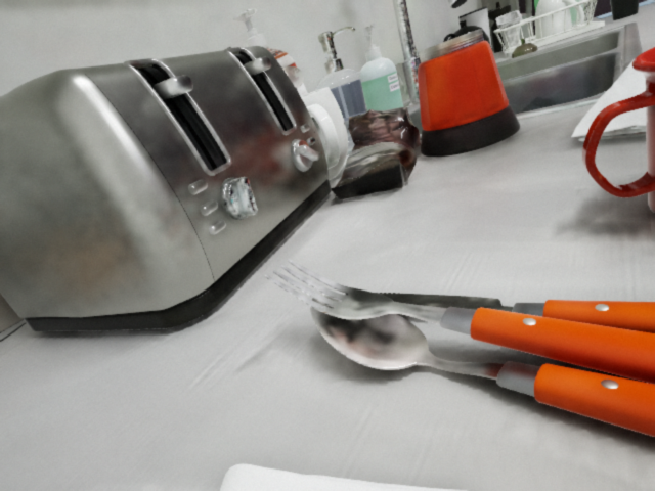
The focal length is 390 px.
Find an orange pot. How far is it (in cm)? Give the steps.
Position in the image: (470, 81)
Opposite edges: (441, 56), (474, 150)
Apparent size = sqrt((474 - 441)^2 + (150 - 56)^2) = 100 px
Physical size ≈ 10.8 cm
Depth = focal length * physical size / apparent size = 390 * 10.8 / 100 = 42.1 cm
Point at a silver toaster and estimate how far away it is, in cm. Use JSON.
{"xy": [111, 198], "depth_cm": 23.6}
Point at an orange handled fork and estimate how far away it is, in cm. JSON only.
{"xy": [588, 351], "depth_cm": 12.9}
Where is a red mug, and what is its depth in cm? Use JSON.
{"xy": [623, 106], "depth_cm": 19.1}
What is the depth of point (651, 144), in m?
0.198
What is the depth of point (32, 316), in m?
0.343
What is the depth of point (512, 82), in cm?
83.6
